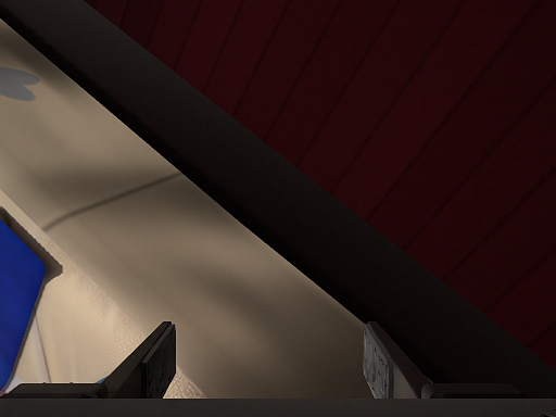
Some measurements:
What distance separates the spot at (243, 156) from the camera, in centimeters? About 79.4 centimeters
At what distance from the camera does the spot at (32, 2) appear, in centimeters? About 86.5 centimeters
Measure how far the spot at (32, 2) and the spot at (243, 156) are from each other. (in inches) About 21.4 inches
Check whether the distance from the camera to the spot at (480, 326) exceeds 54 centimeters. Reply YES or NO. YES
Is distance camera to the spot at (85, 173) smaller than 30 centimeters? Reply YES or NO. NO
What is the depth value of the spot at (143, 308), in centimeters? About 40.8 centimeters
